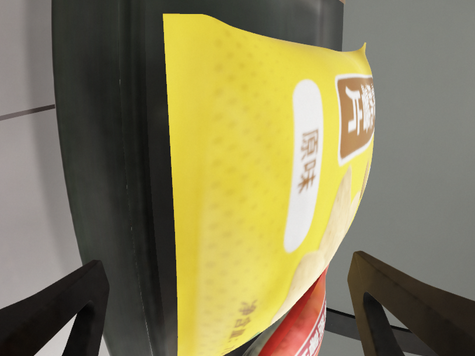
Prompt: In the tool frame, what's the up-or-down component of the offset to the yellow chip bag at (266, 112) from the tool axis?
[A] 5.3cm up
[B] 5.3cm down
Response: [A]

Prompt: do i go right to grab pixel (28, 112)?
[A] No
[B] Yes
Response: [A]

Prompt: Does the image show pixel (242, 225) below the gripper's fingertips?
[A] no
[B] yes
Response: [A]

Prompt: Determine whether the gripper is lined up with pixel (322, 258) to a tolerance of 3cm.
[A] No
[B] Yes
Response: [A]

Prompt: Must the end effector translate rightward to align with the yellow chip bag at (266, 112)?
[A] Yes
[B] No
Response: [A]

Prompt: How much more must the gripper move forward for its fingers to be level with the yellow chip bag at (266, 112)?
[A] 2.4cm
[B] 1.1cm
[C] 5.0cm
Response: [B]

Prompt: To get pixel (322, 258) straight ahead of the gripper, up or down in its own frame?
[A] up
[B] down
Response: [B]

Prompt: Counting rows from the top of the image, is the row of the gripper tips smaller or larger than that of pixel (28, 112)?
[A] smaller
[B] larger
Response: [B]

